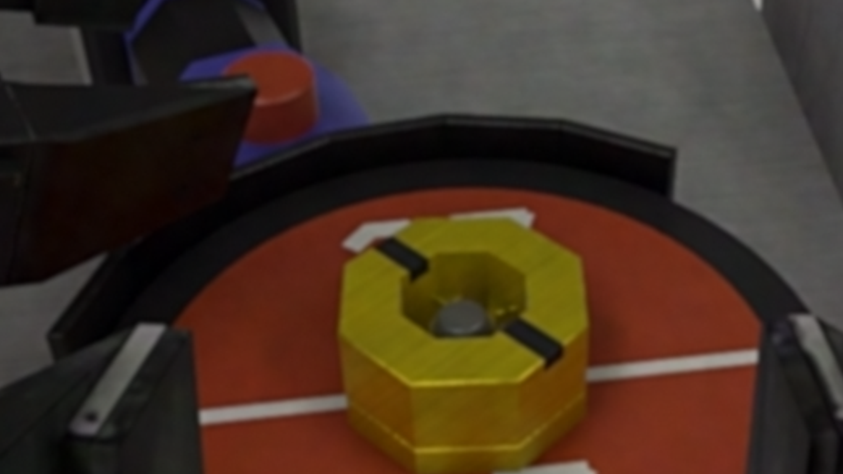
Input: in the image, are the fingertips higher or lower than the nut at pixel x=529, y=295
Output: Lower.
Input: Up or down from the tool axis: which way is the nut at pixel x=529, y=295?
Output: Down.
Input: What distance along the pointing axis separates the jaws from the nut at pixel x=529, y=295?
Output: Roughly 0.086 meters.
